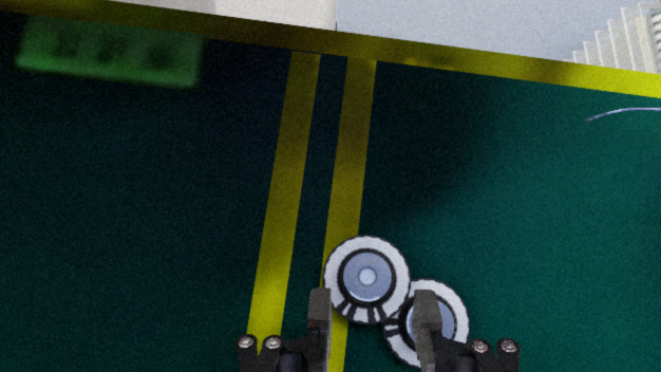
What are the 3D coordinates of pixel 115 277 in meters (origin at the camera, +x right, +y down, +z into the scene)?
(-0.099, 0.042, 0.210)

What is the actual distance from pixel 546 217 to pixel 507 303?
0.048 m

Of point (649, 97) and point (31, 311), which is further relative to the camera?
point (649, 97)

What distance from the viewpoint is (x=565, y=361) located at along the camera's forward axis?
0.212m

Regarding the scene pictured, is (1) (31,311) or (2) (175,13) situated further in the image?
(2) (175,13)

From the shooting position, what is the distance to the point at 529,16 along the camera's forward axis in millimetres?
1123

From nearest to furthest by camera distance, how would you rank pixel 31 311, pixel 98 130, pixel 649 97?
pixel 31 311 < pixel 98 130 < pixel 649 97

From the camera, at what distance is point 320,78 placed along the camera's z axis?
23.8 centimetres

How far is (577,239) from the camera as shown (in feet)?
0.740

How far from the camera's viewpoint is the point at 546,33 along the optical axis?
111.5 centimetres

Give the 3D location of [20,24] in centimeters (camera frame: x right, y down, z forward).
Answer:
(-16.0, -8.3, 23.6)

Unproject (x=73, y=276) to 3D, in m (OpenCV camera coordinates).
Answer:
(-0.118, 0.041, 0.209)

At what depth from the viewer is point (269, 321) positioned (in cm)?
20.8

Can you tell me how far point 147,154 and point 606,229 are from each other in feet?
0.758

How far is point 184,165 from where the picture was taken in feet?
0.733

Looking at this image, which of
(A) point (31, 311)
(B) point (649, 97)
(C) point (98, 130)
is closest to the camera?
(A) point (31, 311)

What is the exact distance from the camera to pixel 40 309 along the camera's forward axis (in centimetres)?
20.5

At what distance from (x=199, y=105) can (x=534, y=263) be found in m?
0.184

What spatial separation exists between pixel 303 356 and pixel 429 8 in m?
1.108

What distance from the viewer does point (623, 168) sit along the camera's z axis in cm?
23.5

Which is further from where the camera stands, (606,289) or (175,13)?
(175,13)

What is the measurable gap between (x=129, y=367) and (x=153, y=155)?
0.319ft

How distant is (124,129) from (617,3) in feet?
4.291
